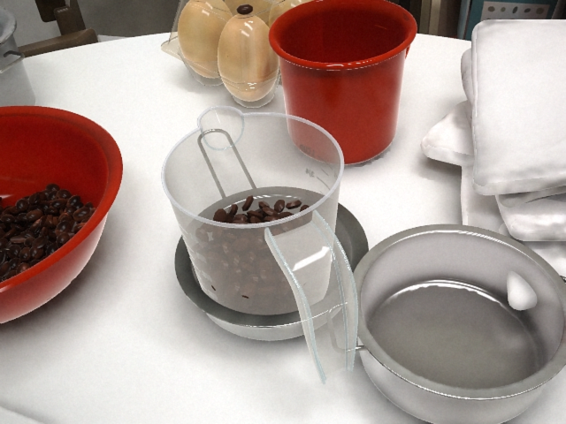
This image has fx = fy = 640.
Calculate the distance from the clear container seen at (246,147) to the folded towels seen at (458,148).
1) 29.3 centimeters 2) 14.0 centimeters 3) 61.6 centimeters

2

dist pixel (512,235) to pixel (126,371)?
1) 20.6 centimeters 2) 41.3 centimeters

1

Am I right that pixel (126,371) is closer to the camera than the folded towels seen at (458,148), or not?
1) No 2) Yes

2

